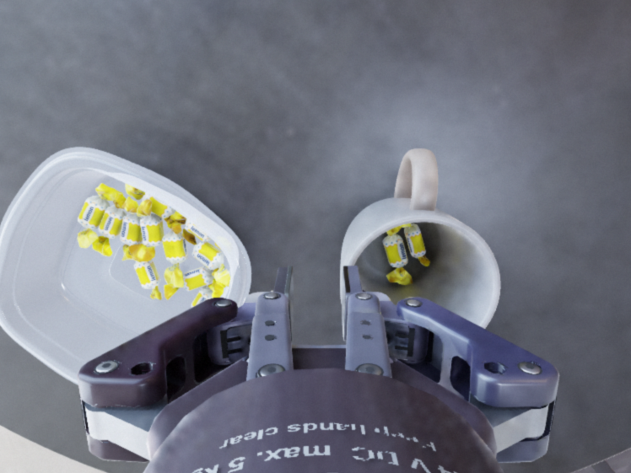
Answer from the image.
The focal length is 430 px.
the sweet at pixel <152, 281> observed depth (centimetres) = 34
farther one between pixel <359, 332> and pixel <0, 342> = pixel <0, 342>
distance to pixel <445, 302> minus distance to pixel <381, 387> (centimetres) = 22
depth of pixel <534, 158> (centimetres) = 33
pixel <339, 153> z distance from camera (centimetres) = 33
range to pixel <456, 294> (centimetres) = 29
